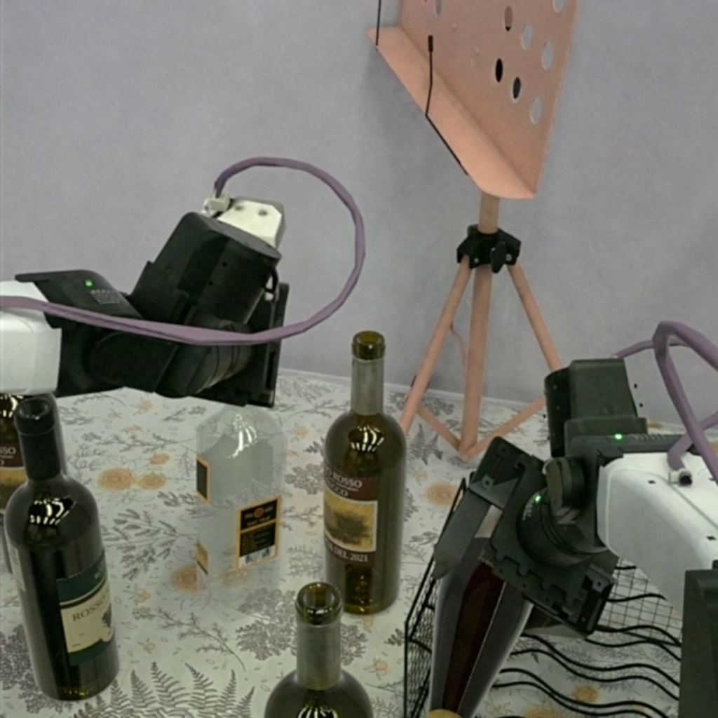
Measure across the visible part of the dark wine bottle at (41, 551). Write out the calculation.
Physical span ≈ 7.4 cm
Edge pixels: (9, 556), (103, 542)
Span in pixels = √((103 - 9)² + (556 - 542)²) = 95 px
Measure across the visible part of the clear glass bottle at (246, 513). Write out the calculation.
Physical span ≈ 7.9 cm
Edge pixels: (197, 513), (283, 513)
Span in pixels = 283 - 197 = 86 px
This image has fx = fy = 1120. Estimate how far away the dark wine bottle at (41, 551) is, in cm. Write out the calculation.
Depth = focal length × physical span / span in pixels = 1120 × 7.4 / 95 = 87.2 cm
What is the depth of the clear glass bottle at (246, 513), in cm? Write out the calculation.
Depth = focal length × physical span / span in pixels = 1120 × 7.9 / 86 = 102.9 cm
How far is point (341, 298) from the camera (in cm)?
71.2
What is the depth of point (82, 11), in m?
1.25
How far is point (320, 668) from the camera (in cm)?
70.2
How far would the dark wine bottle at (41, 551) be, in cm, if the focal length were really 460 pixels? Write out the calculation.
Depth = focal length × physical span / span in pixels = 460 × 7.4 / 95 = 35.8 cm
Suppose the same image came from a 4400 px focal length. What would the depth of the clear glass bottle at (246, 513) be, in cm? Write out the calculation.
Depth = focal length × physical span / span in pixels = 4400 × 7.9 / 86 = 404.2 cm
